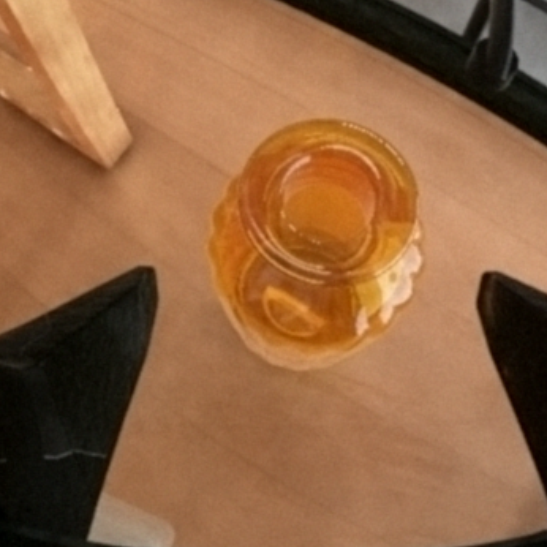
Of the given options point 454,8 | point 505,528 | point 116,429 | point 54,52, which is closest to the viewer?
point 116,429

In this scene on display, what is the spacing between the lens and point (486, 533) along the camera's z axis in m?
0.17

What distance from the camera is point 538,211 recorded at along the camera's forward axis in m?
0.20

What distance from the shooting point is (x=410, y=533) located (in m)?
0.17

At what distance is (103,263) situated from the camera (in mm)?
198

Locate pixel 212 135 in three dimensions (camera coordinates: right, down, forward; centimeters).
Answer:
(-2.8, -6.2, 21.3)

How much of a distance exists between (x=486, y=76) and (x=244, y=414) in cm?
17.4

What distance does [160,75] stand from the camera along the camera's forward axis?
0.22 metres

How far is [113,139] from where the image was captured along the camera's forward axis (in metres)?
0.20

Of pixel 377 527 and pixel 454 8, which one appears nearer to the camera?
pixel 377 527

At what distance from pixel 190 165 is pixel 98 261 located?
2.28 inches

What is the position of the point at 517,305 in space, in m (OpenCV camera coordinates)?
(0.051, 0.008, 0.095)

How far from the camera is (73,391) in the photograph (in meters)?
0.08

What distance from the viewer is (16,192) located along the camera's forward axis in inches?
8.14

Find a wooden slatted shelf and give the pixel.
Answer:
(67, 98)

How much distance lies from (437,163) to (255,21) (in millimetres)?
120

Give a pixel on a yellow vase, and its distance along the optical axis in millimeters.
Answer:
(320,204), 167 millimeters

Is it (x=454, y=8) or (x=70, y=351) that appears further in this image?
(x=454, y=8)

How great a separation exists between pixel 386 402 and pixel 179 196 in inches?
4.71
